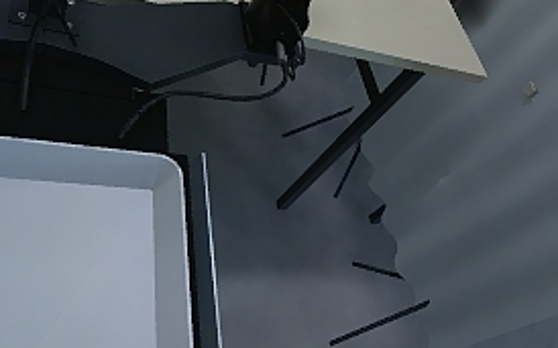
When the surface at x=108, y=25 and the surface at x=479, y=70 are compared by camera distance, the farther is the surface at x=479, y=70.
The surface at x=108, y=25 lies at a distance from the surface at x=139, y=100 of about one hundred seven millimetres.
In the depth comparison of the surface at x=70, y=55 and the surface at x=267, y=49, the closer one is the surface at x=70, y=55.
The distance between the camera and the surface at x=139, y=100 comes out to six hundred thirty-two millimetres.
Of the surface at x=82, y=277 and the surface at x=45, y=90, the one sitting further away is the surface at x=45, y=90.
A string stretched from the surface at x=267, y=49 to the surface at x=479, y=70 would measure five hundred sixty-eight millimetres.
